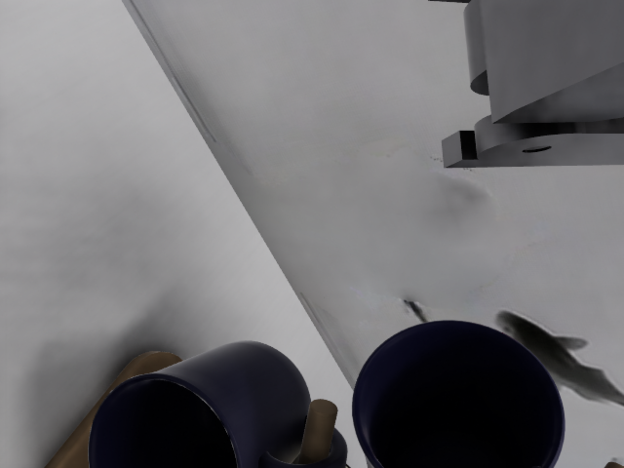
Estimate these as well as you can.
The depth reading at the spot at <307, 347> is 48.8 centimetres.
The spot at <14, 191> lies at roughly 30.8 centimetres from the camera.
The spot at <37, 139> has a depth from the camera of 32.1 centimetres.
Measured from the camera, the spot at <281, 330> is 46.4 centimetres away.
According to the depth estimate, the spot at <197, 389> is 23.5 centimetres from the camera.
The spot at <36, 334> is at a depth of 31.1 centimetres.
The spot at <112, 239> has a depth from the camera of 35.2 centimetres.
